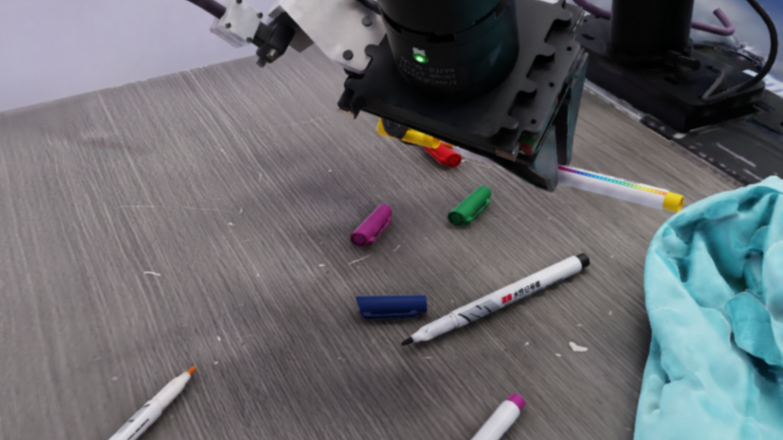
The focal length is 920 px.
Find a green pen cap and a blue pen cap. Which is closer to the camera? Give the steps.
Green pen cap: at (482, 196), depth ≈ 63.2 cm
Blue pen cap: at (417, 305), depth ≈ 54.0 cm
Comparison: 54.0 < 63.2
Closer: blue pen cap
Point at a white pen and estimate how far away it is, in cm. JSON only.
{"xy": [551, 276], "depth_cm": 55.0}
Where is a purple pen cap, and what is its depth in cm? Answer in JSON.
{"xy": [372, 228], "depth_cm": 61.2}
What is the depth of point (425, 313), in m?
0.544
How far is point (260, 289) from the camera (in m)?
0.584
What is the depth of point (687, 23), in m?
0.728
